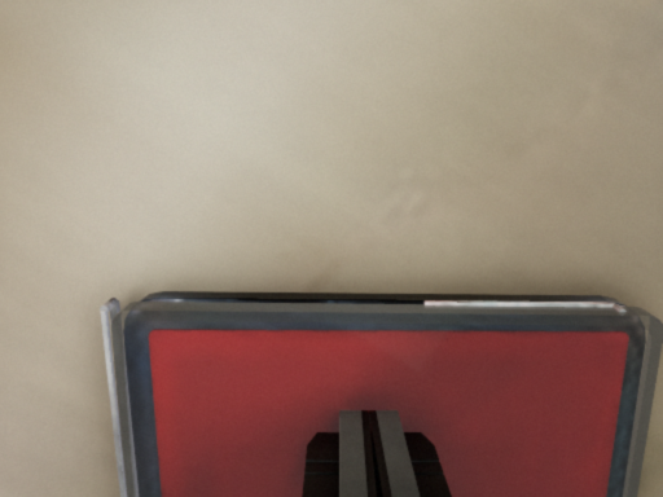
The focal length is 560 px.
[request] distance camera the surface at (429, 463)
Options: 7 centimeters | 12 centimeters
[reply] 12 centimeters
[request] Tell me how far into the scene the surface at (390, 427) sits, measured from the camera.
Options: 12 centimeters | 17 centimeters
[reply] 12 centimeters
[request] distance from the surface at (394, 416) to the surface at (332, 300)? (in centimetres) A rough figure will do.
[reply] 3 centimeters
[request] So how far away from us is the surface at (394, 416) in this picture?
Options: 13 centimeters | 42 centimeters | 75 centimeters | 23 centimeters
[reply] 13 centimeters
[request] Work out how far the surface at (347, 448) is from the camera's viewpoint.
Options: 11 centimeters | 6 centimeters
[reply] 11 centimeters
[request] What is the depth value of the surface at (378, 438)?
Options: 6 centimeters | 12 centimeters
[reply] 12 centimeters
